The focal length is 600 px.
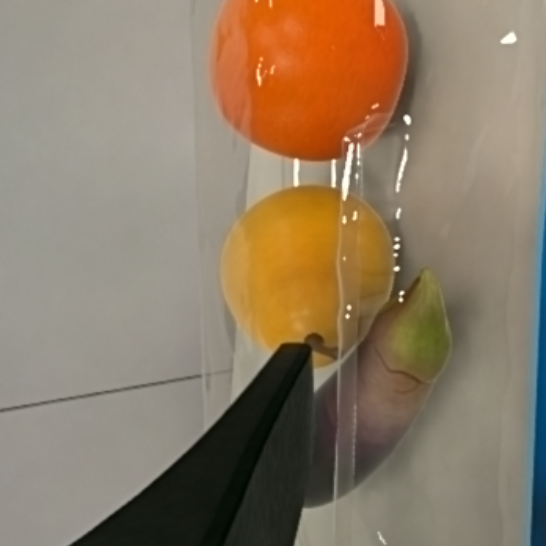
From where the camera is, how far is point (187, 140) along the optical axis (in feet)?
1.490

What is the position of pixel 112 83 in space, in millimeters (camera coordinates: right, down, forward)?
(-103, -129, 418)

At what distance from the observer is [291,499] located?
0.104 m

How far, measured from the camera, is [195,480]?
0.081 meters

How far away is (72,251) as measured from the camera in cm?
48.4

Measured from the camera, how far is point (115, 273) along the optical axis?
19.89 inches

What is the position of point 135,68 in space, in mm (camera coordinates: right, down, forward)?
(-88, -140, 416)

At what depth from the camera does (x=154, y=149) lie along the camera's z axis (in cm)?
45.2

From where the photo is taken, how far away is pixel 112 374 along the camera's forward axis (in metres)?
0.563

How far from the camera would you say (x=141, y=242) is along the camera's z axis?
1.623 feet

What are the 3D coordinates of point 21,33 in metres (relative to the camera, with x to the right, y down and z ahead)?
(-0.148, -0.148, 0.388)

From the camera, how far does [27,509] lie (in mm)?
619
